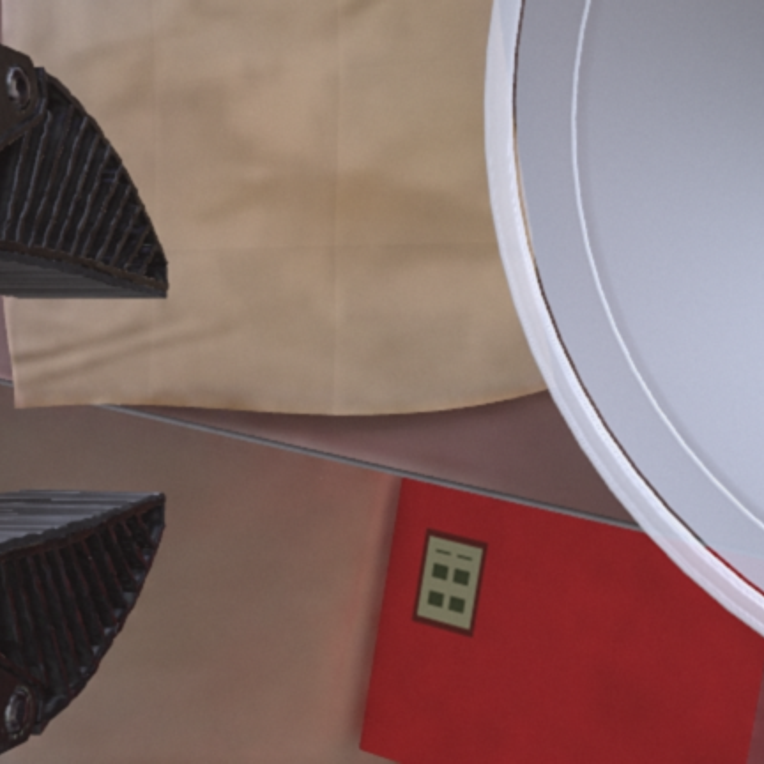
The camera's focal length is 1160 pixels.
**Question:** find the forward offset of the surface at (458, 289) from the fingertips along the gripper's pointing direction
(Unit: millimetres)
**Answer:** 51

**Question:** For the fingertips to meet the surface at (504, 397), what sideways, vertical and forward/back shift is required (millimetres)? Use signs: + is right and down and forward.
**Answer:** 62, 1, 50

**Question:** What's the sideways correction so the jaws line up with the surface at (411, 45) (millimetres)? Use signs: + is right.
**Answer:** 42

**Question:** Do we move right or left to line up with the surface at (458, 289)?
**Answer:** right

**Question:** tcp to the surface at (411, 45) along the approach axis, how far
(Unit: millimetres)
**Answer:** 54

